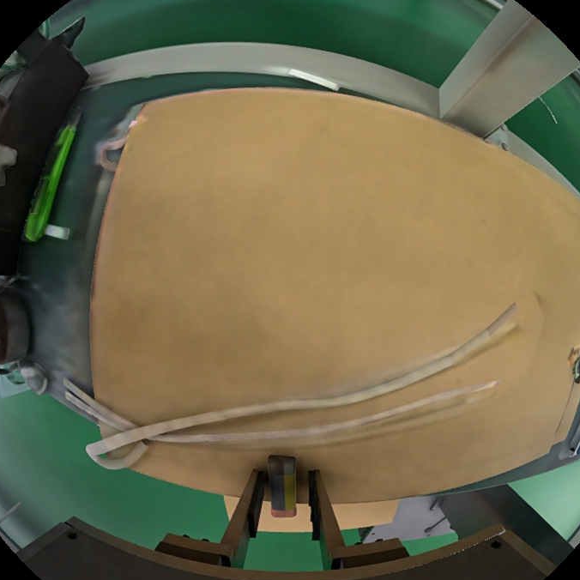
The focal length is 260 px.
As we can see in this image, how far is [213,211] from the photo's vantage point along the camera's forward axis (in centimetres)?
13.5

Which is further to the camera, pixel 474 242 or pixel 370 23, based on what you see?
pixel 370 23

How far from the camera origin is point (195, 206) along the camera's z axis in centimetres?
13.5

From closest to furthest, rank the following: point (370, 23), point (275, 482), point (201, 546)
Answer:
1. point (201, 546)
2. point (275, 482)
3. point (370, 23)

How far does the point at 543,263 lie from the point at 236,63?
0.938ft

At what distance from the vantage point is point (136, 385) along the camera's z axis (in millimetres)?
137

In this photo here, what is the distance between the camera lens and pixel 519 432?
0.137 m

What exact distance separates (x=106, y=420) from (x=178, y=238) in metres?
0.140

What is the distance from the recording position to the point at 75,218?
0.473ft

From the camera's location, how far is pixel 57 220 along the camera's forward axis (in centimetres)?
14.4

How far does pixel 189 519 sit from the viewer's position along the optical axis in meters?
0.909

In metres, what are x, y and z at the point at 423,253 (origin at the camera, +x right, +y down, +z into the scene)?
(0.077, -0.022, 0.135)

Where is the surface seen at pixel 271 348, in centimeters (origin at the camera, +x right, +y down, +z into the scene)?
(-1.0, 3.1, 13.6)

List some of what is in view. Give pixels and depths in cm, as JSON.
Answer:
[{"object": "green utility knife", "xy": [39, 222], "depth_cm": 13.6}, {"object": "large brown cardboard sheet", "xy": [257, 297], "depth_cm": 13.5}, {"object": "white string", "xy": [338, 426], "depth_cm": 13.6}]

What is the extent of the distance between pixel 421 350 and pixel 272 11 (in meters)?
0.360

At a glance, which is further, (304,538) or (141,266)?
(304,538)

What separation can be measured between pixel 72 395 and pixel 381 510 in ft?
2.279

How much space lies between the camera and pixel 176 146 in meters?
0.135
